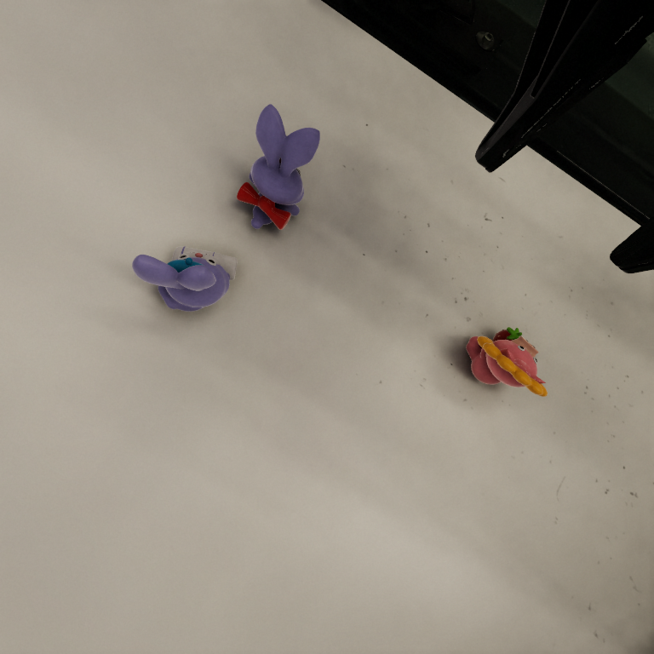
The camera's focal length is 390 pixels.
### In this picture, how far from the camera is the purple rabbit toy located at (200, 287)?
Roughly 20 cm.

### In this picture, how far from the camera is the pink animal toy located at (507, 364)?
Roughly 25 cm.

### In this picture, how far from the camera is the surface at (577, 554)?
Roughly 30 cm.

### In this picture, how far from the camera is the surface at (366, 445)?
Roughly 27 cm.

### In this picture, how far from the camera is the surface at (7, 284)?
Roughly 24 cm.

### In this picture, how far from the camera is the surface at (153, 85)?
Roughly 29 cm.

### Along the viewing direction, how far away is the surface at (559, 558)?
Estimated at 29 cm.

